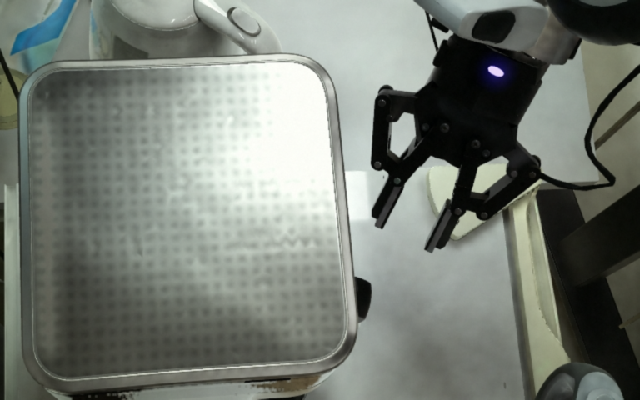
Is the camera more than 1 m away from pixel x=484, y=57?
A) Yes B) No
B
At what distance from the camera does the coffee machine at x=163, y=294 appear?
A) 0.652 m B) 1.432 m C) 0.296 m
A
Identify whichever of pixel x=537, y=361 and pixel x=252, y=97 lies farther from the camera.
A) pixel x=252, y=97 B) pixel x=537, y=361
B
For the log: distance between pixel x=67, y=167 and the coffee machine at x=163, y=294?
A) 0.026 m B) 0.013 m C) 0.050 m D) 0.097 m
D
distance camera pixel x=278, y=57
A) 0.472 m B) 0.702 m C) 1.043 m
B
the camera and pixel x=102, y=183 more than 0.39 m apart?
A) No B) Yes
B
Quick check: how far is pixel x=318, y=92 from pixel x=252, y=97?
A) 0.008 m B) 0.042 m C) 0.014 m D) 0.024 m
B
